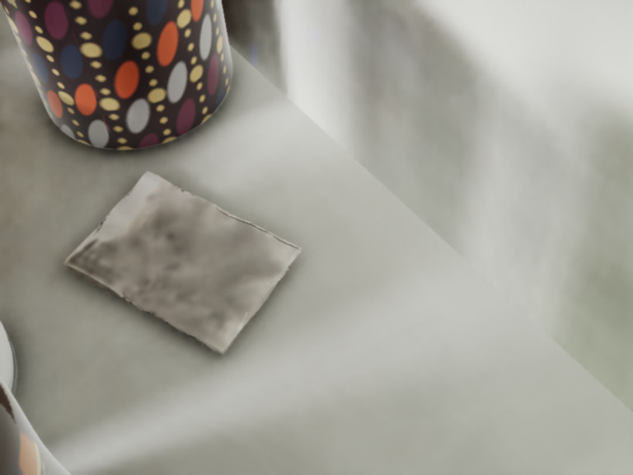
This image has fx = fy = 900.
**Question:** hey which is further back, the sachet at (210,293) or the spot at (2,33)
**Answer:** the spot at (2,33)

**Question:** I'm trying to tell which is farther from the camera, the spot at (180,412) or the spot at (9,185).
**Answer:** the spot at (9,185)

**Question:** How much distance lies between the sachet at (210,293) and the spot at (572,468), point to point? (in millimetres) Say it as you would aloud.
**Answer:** one hundred eighteen millimetres

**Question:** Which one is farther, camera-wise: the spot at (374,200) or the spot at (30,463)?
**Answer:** the spot at (374,200)

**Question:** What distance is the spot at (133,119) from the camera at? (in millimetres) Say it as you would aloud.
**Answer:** three hundred seven millimetres

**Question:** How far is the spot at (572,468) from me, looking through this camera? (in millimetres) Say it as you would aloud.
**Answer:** two hundred forty-three millimetres

